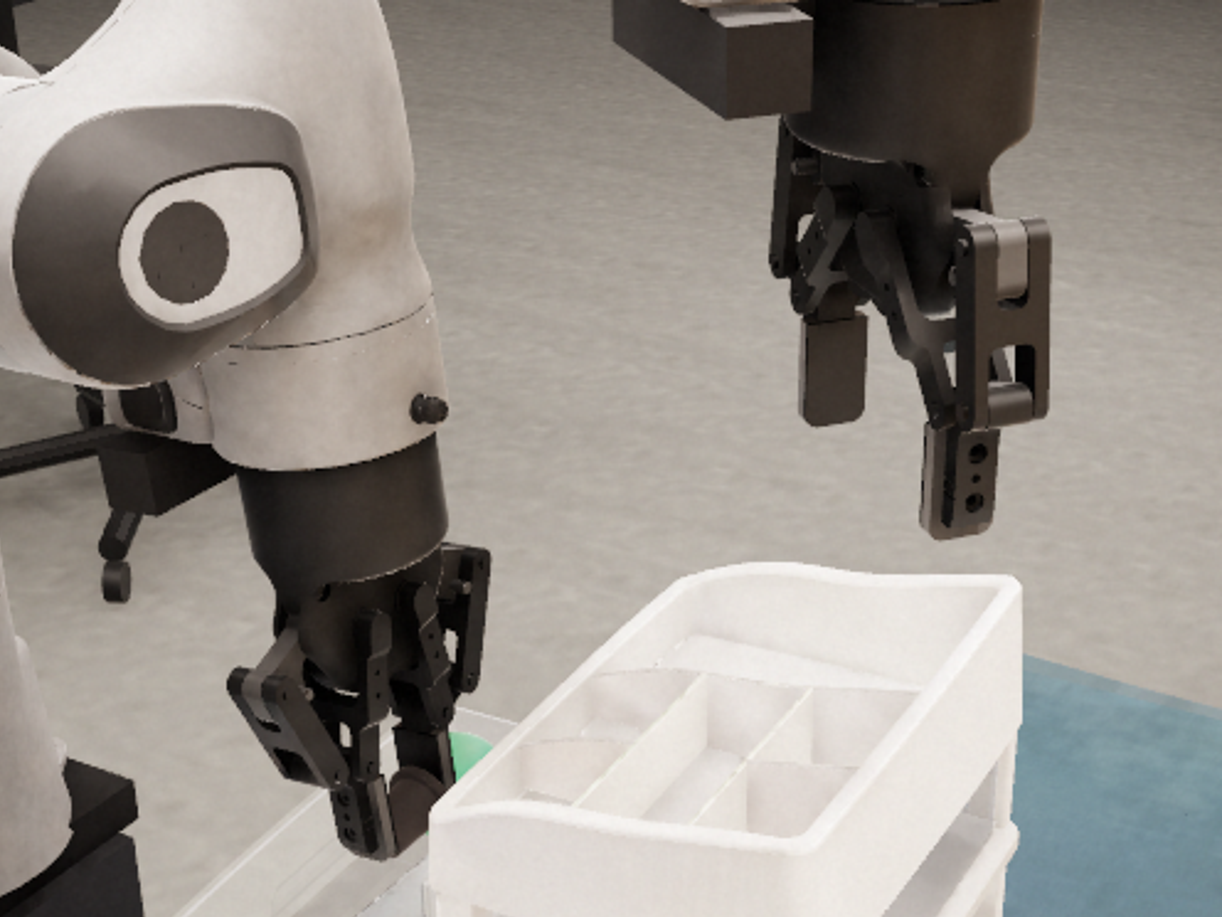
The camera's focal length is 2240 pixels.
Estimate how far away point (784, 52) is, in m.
0.60
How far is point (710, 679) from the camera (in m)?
0.87
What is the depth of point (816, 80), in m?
0.64
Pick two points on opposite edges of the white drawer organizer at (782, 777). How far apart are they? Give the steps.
True size: about 32.5 cm
Opposite edges: (219, 872), (1005, 872)
Size in the image = 1005 - 219 = 786 px
